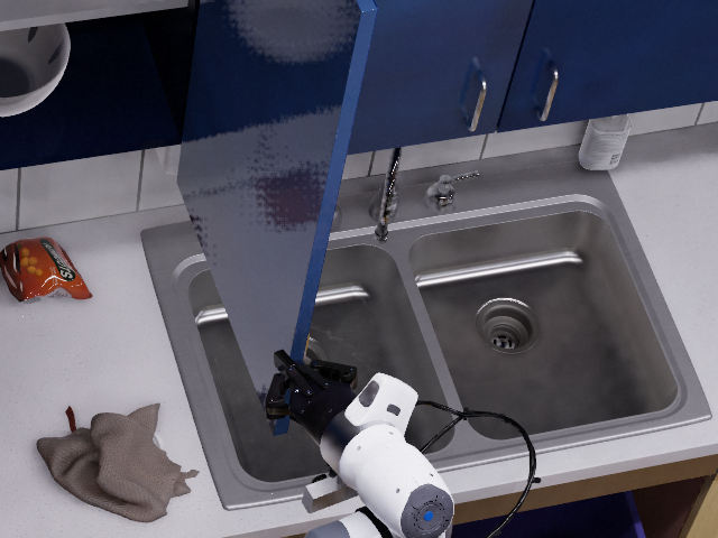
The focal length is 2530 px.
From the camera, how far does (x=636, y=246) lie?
4290 millimetres

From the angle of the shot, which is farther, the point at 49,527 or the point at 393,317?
the point at 393,317

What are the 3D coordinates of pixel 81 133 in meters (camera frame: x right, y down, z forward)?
(-0.379, -0.185, 3.454)

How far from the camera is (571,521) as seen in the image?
15.183 ft

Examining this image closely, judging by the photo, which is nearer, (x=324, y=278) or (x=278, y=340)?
(x=278, y=340)

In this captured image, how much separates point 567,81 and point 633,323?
78.9 centimetres

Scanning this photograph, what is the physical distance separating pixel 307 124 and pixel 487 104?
29.21 inches

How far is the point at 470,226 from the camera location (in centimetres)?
427.7

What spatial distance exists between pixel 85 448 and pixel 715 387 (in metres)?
1.042

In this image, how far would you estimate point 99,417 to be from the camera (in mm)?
3881

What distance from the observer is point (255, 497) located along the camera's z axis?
3898 mm

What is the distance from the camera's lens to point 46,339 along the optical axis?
4.024m

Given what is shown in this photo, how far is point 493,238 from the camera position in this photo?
4.320 meters

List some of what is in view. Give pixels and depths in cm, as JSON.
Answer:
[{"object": "orange snack bag", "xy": [27, 268], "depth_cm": 403.4}, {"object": "brown towel", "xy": [128, 476], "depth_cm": 383.8}, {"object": "faucet spout", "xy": [383, 222], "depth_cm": 394.6}, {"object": "faucet handle", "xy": [445, 186], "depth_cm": 423.5}]

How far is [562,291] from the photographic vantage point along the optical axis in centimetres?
437.5

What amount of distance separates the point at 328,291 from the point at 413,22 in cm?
98.8

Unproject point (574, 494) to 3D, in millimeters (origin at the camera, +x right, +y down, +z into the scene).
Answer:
(355, 372, 4161)
